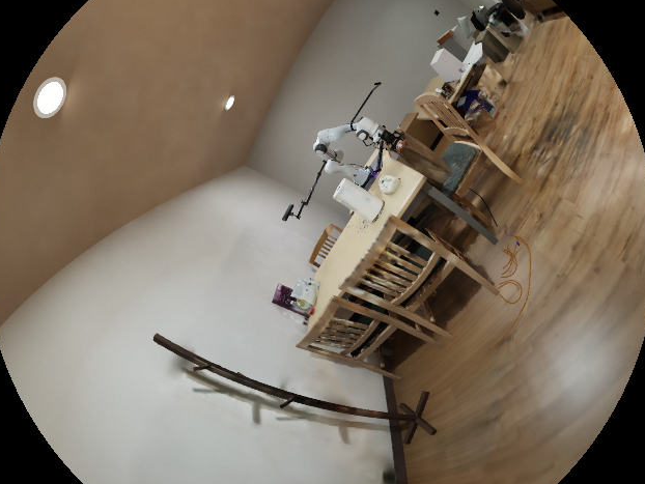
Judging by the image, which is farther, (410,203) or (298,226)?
(298,226)

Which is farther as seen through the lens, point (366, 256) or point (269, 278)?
point (269, 278)

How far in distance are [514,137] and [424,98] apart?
918mm

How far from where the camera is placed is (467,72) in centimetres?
154.0

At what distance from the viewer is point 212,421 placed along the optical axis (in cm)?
77.9

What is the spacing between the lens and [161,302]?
3.805 ft

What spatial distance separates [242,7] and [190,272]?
2.224 m

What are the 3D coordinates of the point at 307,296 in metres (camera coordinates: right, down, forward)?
(-0.116, 0.424, 1.756)

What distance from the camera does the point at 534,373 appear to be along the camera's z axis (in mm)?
628

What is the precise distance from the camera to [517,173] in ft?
3.992

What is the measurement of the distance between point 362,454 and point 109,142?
238.2cm

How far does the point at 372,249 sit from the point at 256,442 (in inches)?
43.22

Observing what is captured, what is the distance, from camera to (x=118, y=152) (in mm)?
1018

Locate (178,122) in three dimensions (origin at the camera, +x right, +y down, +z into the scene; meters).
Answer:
(-1.211, -1.013, 1.523)

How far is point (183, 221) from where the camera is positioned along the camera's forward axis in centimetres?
190.1

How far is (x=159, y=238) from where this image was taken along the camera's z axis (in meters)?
1.556

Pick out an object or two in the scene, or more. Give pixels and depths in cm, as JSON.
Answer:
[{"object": "white pouch", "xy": [311, 293], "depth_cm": 178.4}, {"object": "white paper towel roll", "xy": [349, 194], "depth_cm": 133.9}, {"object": "chair", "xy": [419, 252], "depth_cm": 131.4}, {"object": "brown paper bag", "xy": [437, 167], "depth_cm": 133.7}]

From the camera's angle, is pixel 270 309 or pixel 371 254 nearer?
pixel 371 254
